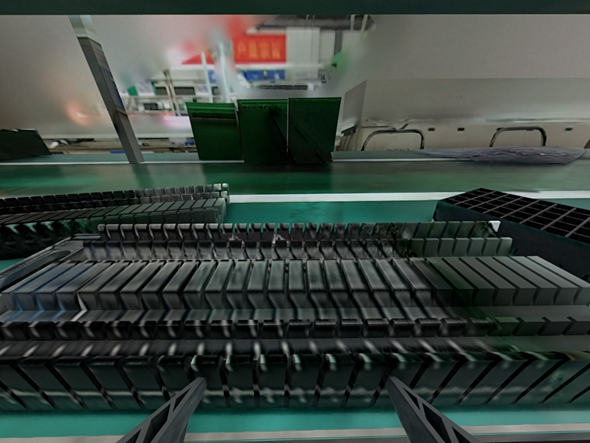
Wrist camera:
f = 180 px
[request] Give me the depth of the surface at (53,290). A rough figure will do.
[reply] 0.13 m
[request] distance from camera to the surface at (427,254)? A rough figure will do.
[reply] 0.18 m
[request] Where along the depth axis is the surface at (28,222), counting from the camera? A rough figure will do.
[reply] 0.22 m
